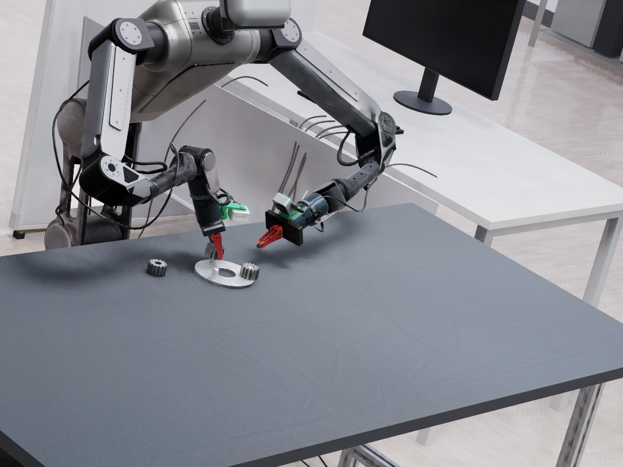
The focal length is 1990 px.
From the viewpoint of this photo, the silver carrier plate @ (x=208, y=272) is 14.6 feet away.
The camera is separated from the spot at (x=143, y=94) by 15.0 feet.
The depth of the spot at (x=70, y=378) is 12.5 feet.
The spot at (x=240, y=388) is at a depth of 13.0 feet.
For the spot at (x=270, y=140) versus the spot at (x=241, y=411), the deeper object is the spot at (x=270, y=140).
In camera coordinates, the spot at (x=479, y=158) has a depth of 20.2 feet.
